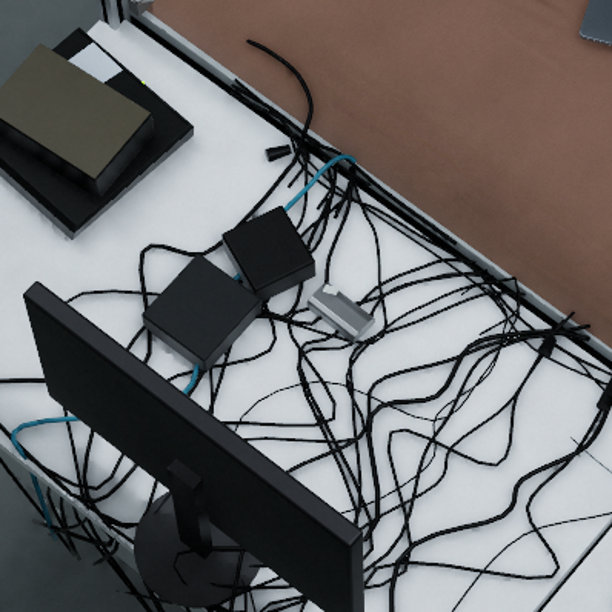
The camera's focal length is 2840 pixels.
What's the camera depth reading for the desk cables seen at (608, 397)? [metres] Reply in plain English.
Seen from the camera, the desk cables seen at (608, 397) lies at a depth of 4.40 m.

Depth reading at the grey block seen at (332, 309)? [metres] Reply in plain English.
The distance between the lens and the grey block seen at (332, 309) is 4.48 m.

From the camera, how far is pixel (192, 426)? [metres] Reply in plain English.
Pixel (192, 426) is at a depth of 3.90 m.

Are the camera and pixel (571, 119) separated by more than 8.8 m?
no

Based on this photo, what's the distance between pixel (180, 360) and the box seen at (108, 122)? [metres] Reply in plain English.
The 3D distance between pixel (180, 360) and the box seen at (108, 122) comes to 0.40 m.

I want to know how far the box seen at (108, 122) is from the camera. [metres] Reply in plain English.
The camera sees the box seen at (108, 122) at a depth of 4.53 m.

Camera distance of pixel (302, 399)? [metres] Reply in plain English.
Measured from the camera, pixel (302, 399) is 4.44 m away.

